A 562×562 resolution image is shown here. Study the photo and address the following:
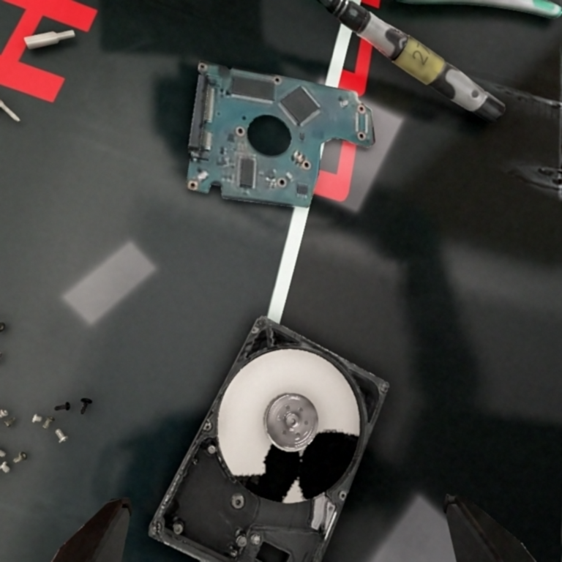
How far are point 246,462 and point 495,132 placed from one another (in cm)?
23.7

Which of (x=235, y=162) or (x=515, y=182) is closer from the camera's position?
(x=235, y=162)

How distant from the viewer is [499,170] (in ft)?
0.840

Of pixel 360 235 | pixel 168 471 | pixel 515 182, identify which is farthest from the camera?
pixel 515 182

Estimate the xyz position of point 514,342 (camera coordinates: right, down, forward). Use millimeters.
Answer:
(126, 33, 231)

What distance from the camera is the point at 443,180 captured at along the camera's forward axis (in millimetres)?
245

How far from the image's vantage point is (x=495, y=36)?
0.924 feet

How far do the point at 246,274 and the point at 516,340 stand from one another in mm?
151

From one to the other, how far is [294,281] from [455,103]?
0.511 ft

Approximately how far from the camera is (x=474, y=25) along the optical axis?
28.0cm

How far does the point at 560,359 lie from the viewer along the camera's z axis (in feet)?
0.769

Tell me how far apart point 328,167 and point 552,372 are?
0.165 meters

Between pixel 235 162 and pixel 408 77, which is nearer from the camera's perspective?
pixel 235 162

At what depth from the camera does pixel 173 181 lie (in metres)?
0.209

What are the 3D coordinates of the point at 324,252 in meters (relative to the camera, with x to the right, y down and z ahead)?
(0.022, -0.014, 0.218)

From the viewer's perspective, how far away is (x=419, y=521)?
19.7cm

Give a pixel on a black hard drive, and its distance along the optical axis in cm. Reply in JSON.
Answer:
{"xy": [221, 519], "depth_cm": 17.7}

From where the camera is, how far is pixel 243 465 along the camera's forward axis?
0.181 metres

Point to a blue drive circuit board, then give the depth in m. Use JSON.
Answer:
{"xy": [263, 173], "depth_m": 0.218}

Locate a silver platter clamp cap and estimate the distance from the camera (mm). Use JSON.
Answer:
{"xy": [296, 417], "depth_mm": 187}
